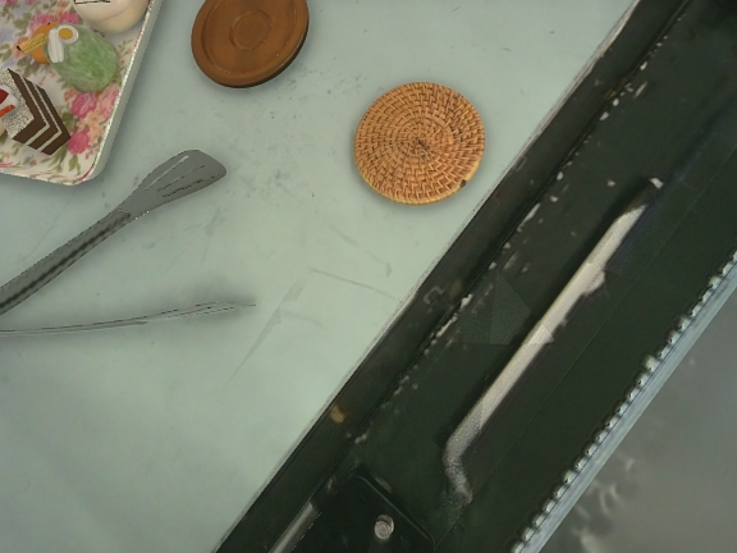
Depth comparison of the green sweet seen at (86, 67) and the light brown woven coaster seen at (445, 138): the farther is the green sweet.
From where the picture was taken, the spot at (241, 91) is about 0.313 m away.
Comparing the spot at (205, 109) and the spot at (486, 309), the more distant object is the spot at (205, 109).
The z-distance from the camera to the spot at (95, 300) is 0.313 m.
